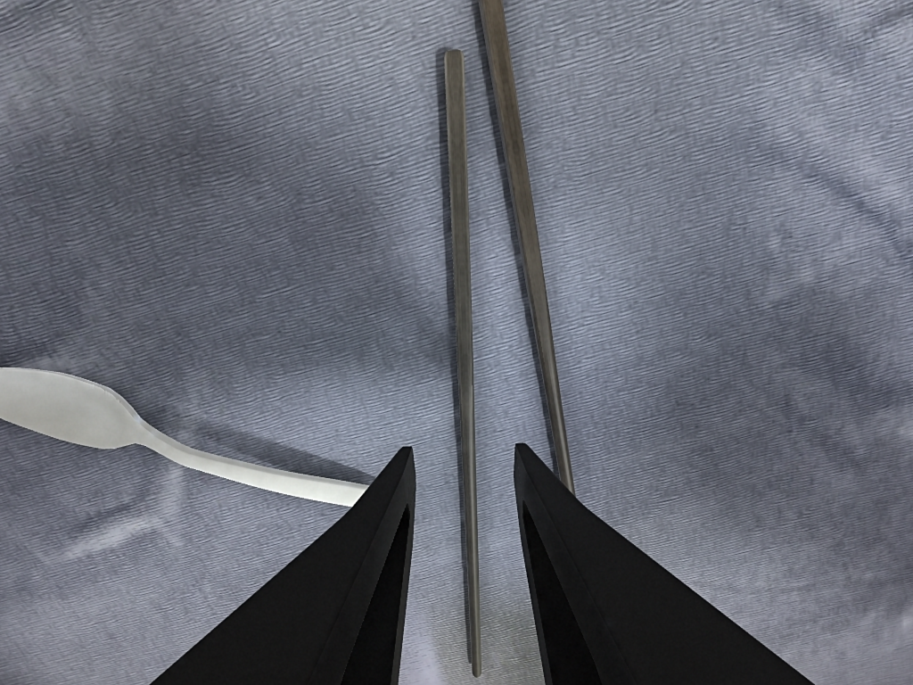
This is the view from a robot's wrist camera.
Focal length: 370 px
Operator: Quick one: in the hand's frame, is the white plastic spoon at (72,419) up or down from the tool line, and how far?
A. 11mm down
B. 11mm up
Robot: A
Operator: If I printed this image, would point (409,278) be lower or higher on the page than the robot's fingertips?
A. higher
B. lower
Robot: A
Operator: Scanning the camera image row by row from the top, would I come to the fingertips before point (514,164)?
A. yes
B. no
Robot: B
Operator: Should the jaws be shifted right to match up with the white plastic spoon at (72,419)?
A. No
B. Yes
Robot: A
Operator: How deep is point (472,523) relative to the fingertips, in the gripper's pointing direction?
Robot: 20mm
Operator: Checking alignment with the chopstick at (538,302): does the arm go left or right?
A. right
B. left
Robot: A
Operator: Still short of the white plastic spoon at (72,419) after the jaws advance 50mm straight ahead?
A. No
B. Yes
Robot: A
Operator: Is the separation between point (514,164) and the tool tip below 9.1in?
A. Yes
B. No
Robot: A
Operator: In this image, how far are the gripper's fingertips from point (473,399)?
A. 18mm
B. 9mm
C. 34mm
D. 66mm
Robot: C
